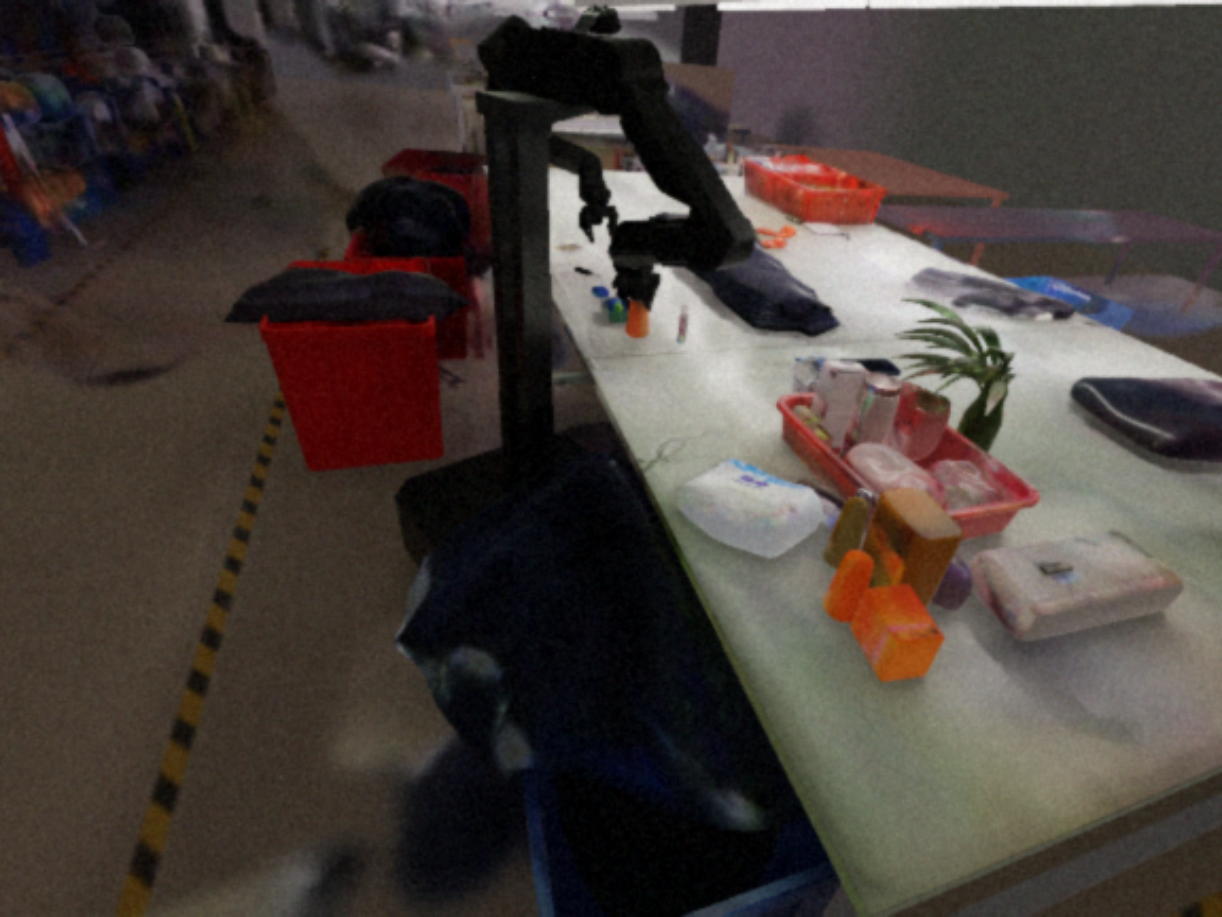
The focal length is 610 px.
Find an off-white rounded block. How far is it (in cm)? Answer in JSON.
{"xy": [1017, 582], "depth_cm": 84.0}
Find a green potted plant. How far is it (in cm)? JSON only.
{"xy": [987, 423], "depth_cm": 112.4}
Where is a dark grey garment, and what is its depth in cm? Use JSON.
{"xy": [421, 296], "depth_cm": 216.9}
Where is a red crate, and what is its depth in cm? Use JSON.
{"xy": [372, 391], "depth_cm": 211.4}
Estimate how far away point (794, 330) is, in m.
1.699
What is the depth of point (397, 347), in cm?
205.1
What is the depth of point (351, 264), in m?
2.488
